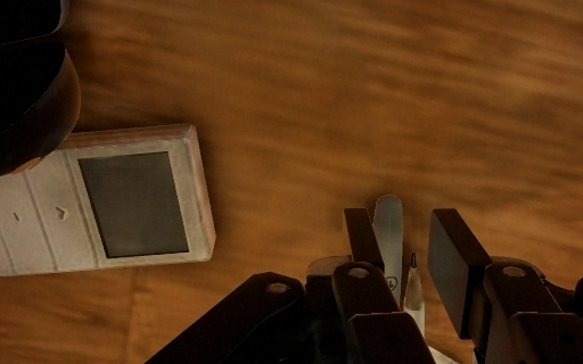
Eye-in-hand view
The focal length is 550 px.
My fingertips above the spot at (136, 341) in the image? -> Yes
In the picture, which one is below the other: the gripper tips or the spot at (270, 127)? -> The gripper tips
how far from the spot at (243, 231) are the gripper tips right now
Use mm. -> ~54 mm
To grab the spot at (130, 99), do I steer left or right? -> Left
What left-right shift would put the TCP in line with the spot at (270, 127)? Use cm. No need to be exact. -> Left by 4 cm
